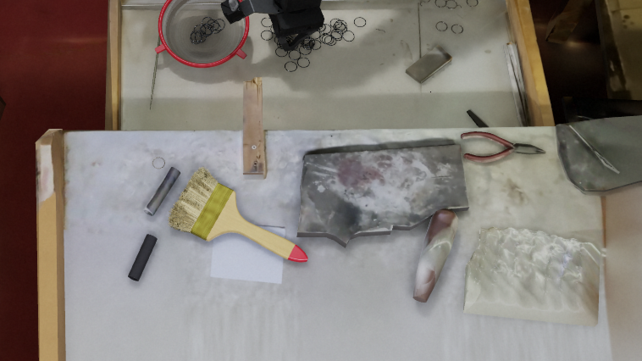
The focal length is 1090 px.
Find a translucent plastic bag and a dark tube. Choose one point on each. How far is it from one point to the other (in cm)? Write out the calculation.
Translucent plastic bag: at (552, 273), depth ~ 138.1 cm
Dark tube: at (145, 252), depth ~ 139.9 cm
Difference in the image plane ~ 52.0 cm
Depth difference = 139.9 - 138.1 = 1.8 cm
Distance = sqrt(difference in the image plane**2 + depth difference**2) = sqrt(52.0**2 + 1.8**2) = 52.0 cm
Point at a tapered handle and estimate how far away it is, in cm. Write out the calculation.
Pixel: (444, 237)
Opposite edges: (418, 301), (449, 209)
Span in pixels = sqrt((449 - 418)**2 + (301 - 209)**2) = 97 px
True span ~ 12.7 cm
Depth = focal length * true span / span in pixels = 1090 * 12.7 / 97 = 142.7 cm
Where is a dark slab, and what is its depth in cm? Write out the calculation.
Pixel: (342, 213)
Opposite edges: (300, 203), (467, 191)
Span in pixels = sqrt((467 - 300)**2 + (203 - 191)**2) = 167 px
True span ~ 22.0 cm
Depth = focal length * true span / span in pixels = 1090 * 22.0 / 167 = 143.6 cm
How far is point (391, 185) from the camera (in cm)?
142.7
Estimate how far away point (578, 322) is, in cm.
137.0
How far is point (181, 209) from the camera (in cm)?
141.5
